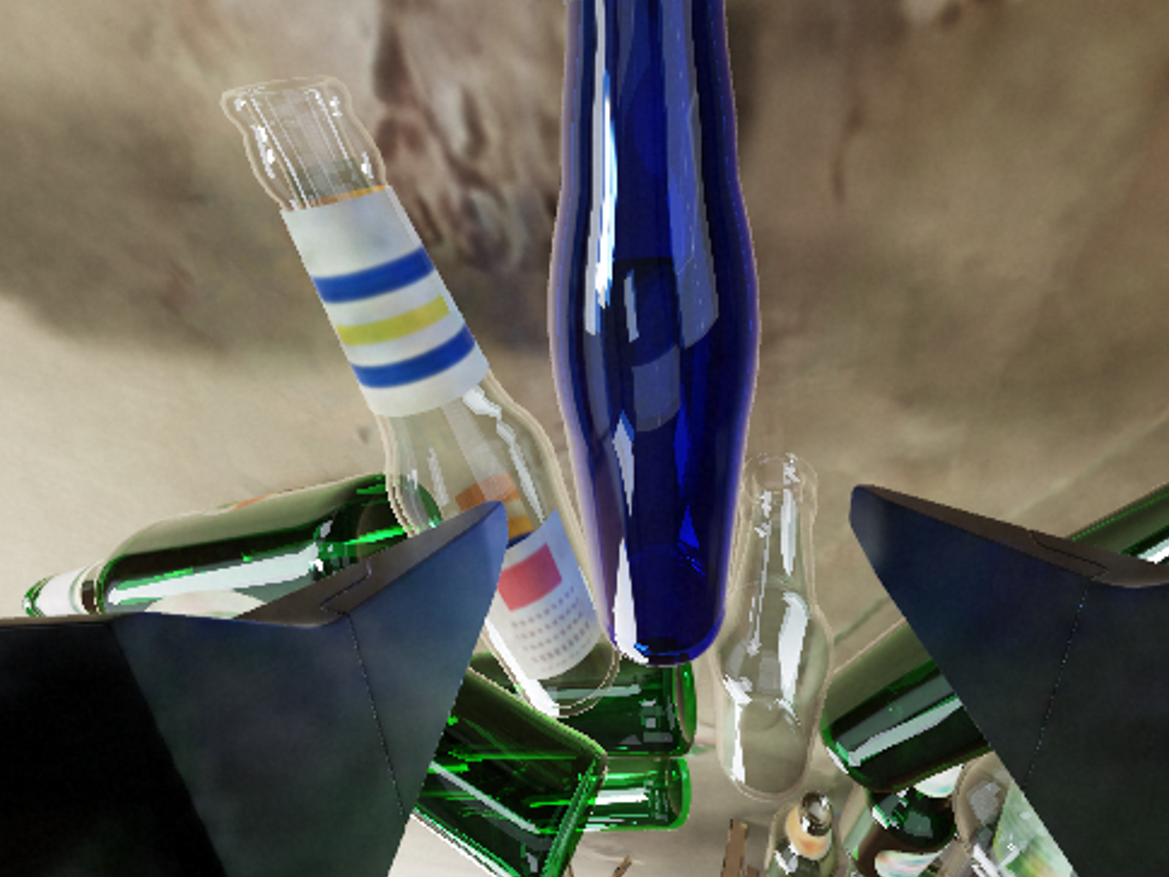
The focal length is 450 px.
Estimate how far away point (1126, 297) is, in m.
0.148
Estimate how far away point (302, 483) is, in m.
0.240
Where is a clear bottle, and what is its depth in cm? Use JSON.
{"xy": [321, 150], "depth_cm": 10.4}
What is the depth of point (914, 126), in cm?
12.6
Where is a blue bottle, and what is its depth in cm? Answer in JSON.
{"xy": [639, 232], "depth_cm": 9.7}
